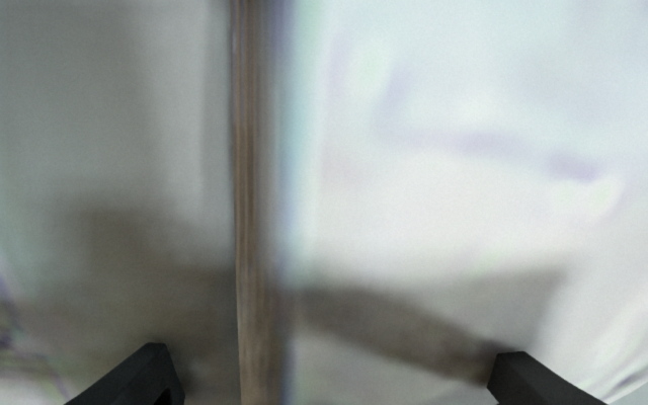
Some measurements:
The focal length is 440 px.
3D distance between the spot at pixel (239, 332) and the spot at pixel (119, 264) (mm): 25
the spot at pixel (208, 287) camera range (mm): 82
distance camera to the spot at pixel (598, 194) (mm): 65
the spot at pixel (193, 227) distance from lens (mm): 74
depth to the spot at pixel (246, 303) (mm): 77
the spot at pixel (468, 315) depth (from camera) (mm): 78
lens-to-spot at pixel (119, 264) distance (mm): 81
